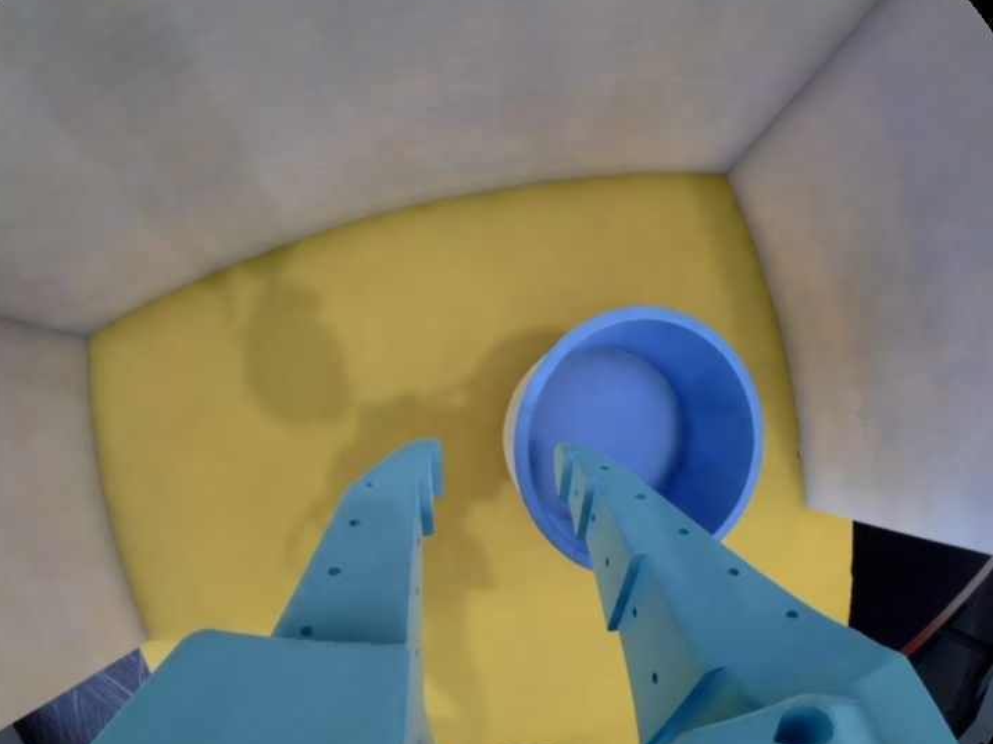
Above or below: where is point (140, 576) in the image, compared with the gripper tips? below
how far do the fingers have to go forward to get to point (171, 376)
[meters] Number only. 0.136
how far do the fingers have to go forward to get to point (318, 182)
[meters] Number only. 0.133
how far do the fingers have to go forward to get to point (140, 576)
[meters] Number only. 0.070
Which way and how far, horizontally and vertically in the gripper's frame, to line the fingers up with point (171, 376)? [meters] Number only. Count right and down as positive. (-0.201, 0.037)
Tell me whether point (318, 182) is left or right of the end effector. left
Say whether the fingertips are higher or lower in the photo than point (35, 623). higher
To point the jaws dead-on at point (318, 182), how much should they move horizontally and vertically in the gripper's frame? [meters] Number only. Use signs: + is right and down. (-0.080, -0.067)
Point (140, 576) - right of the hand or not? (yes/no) no
